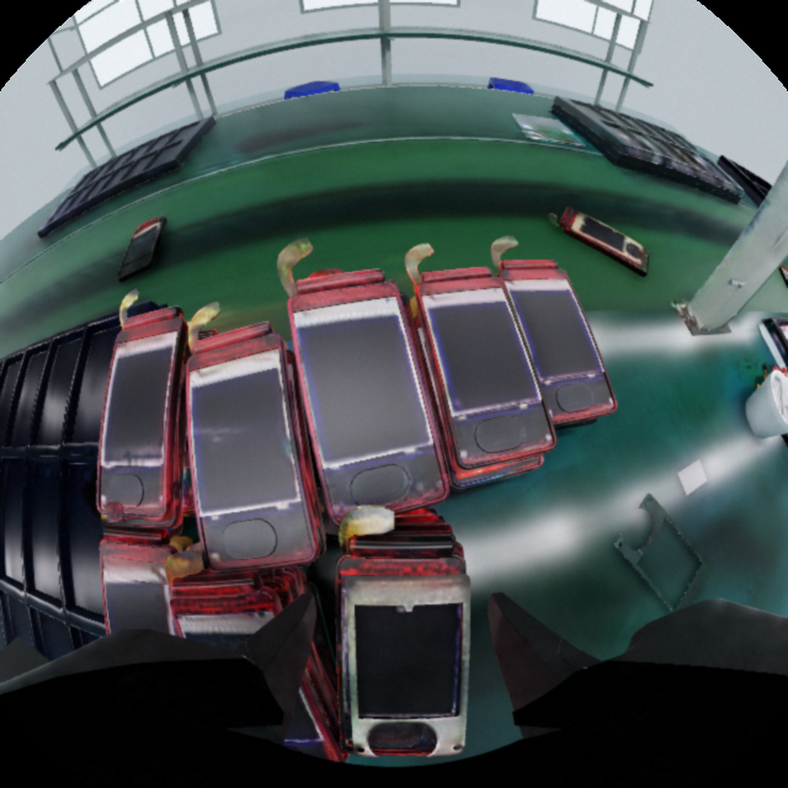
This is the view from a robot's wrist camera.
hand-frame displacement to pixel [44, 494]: 28.6 cm to the left, 1.4 cm down and 5.9 cm forward
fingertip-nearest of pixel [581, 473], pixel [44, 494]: Pixel [581, 473]
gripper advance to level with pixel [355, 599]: 1.3 cm
